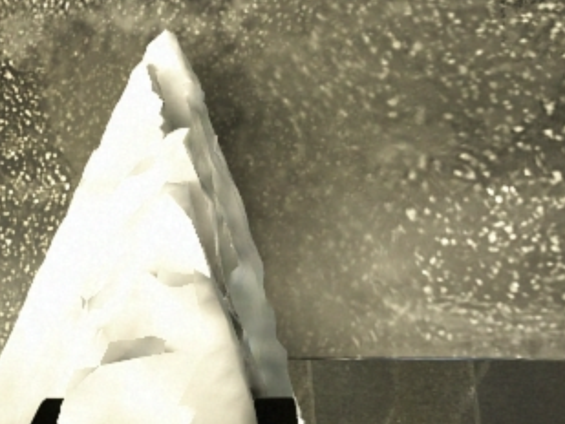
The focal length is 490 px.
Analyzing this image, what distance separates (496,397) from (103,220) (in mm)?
1055

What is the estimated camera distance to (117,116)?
13.3 cm

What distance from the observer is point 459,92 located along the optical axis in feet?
0.629

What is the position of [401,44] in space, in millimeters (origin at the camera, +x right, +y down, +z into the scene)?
(46, -66, 195)

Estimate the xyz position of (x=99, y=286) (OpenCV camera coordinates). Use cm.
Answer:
(-3.9, 1.6, 10.4)

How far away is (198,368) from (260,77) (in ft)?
0.493

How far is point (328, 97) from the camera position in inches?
7.81

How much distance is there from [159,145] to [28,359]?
60mm

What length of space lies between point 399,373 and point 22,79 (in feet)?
3.172

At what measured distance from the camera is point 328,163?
0.198 m

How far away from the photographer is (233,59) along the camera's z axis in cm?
20.4

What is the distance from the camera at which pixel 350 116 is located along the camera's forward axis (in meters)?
0.197

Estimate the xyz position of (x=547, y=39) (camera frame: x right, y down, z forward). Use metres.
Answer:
(0.096, -0.064, 0.188)

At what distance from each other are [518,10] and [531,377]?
973 millimetres

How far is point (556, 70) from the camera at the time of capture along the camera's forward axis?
0.187 metres

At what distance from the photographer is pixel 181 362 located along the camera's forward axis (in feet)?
0.244

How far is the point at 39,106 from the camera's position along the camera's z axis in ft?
0.709

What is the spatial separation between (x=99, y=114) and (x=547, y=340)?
19.7 centimetres
